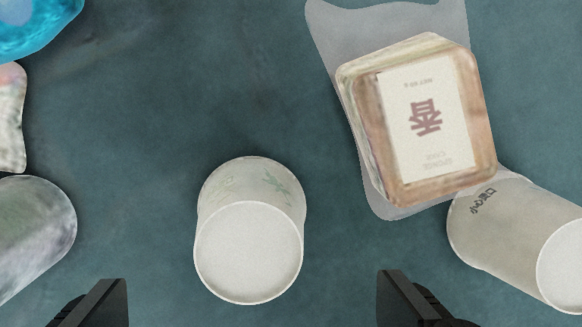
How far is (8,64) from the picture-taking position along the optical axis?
24.9cm

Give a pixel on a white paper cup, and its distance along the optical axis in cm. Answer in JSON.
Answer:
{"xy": [270, 256], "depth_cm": 20.3}

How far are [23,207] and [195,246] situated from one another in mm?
112

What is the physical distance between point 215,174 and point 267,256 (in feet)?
0.272

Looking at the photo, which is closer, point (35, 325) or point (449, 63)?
point (449, 63)

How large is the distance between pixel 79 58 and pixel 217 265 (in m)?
0.158

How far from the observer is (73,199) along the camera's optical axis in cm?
26.9

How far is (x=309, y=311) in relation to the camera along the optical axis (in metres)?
0.292

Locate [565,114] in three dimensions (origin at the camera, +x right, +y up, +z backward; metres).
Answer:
(0.187, 0.033, -0.283)

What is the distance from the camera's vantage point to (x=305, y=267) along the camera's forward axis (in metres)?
0.287

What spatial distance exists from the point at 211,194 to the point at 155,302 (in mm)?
106

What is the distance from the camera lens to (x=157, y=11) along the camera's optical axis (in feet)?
0.837

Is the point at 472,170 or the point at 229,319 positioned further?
the point at 229,319

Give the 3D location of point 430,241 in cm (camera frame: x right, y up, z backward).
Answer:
(9.8, -5.4, -29.0)

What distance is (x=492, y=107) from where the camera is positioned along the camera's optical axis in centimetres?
27.9

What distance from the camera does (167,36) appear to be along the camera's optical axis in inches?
10.14

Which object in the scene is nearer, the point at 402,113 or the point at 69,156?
the point at 402,113

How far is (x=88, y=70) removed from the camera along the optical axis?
10.14 inches

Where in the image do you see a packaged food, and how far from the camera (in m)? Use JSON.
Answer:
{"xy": [435, 108], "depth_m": 0.240}
